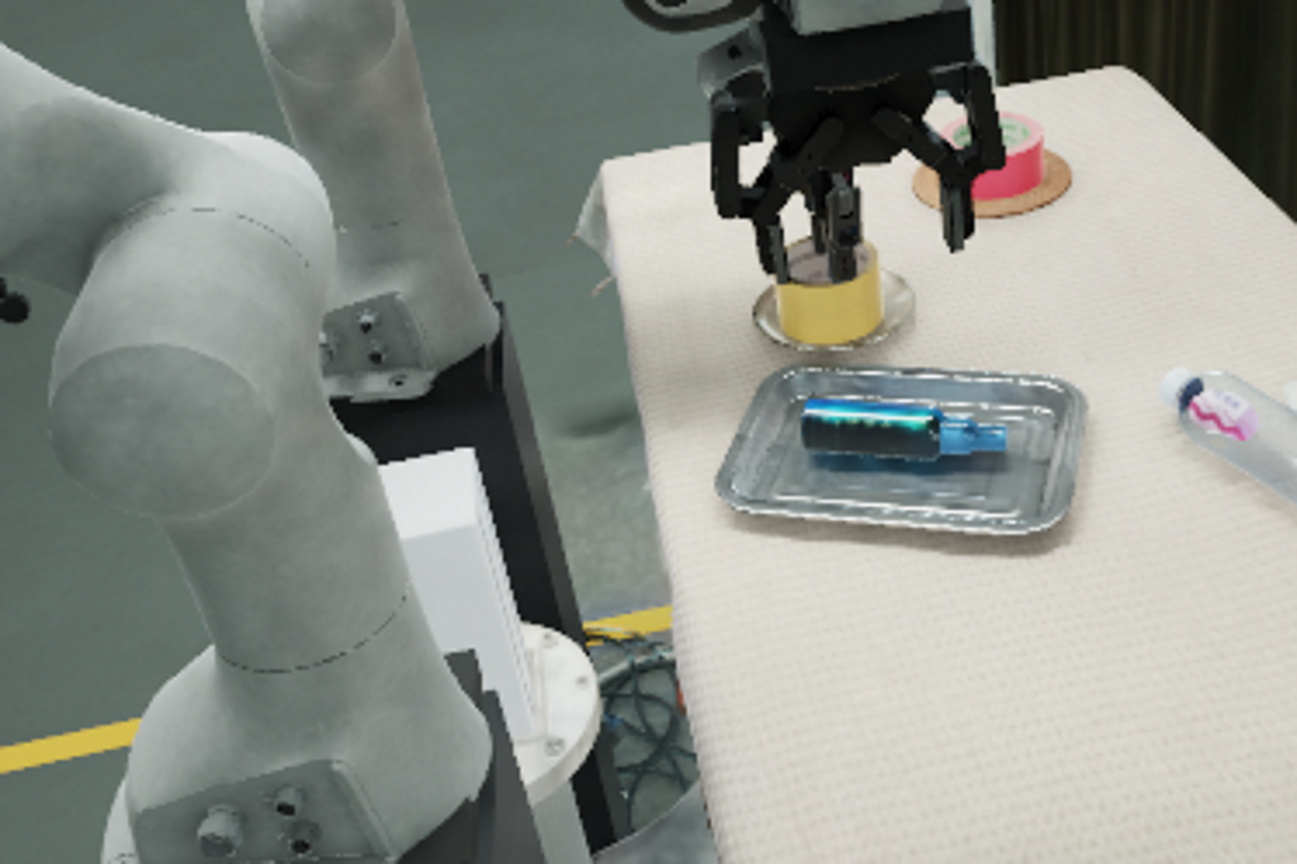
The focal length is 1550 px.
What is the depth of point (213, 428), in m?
0.661
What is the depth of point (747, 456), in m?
1.167
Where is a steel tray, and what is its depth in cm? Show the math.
Position in the image: (1052, 445)
Endpoints: (735, 430), (1077, 460)
Size in pixels = sqrt((1077 - 735)^2 + (460 - 430)^2) = 343 px
Real size: about 26.0 cm
Depth = focal length * real size / size in pixels = 1550 * 26.0 / 343 = 117.5 cm
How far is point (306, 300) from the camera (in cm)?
74.7
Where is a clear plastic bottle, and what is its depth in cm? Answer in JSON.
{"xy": [1288, 470], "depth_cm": 104.6}
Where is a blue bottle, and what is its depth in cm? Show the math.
Position in the image: (823, 414)
Endpoints: (801, 424), (939, 433)
Size in pixels = sqrt((939 - 801)^2 + (433 - 424)^2) = 138 px
Real size: about 10.4 cm
Depth = focal length * real size / size in pixels = 1550 * 10.4 / 138 = 116.8 cm
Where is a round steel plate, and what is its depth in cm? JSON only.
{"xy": [899, 300], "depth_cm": 135.3}
